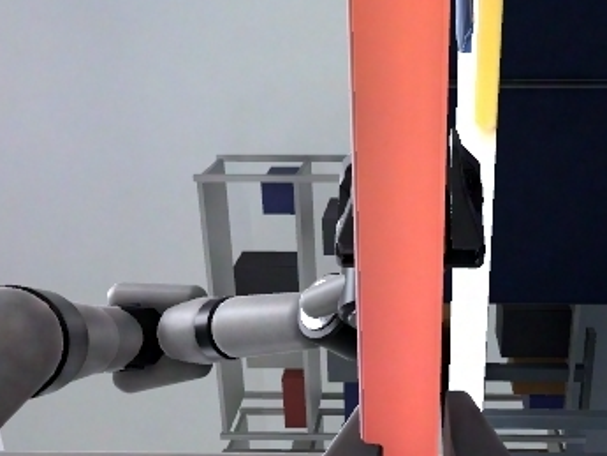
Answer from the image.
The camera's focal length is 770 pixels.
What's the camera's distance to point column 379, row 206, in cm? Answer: Somewhere near 7.5 centimetres.
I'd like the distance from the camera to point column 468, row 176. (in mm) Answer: Around 503 millimetres.
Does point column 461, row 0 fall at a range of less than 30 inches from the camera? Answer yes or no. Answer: No
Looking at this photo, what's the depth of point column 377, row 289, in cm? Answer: Roughly 7.9 centimetres from the viewpoint.
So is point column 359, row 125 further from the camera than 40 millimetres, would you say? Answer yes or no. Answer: Yes
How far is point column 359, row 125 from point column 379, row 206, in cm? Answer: Looks like 0.8 centimetres.
